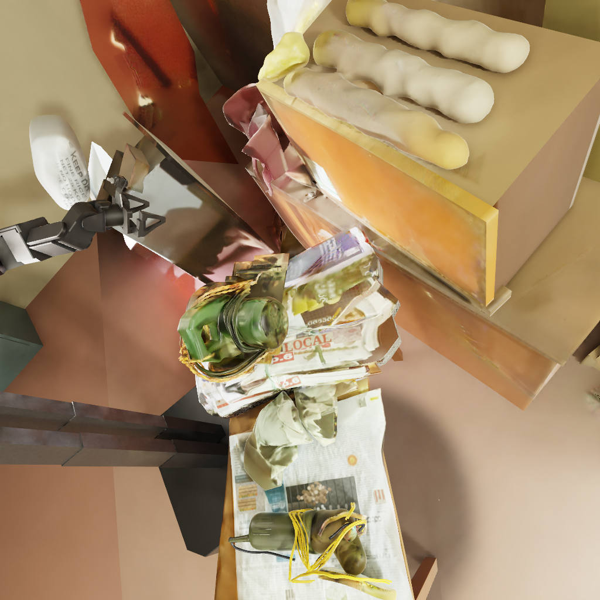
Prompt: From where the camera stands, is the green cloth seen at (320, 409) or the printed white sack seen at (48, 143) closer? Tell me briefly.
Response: That's the green cloth.

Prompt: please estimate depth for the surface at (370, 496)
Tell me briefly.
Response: Depth: 809 mm.

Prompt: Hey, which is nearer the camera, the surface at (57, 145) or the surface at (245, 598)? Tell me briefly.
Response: Looks like the surface at (245, 598).

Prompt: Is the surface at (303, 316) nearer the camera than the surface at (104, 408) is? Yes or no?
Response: yes

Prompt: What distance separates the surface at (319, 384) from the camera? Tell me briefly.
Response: Estimated at 894 mm.

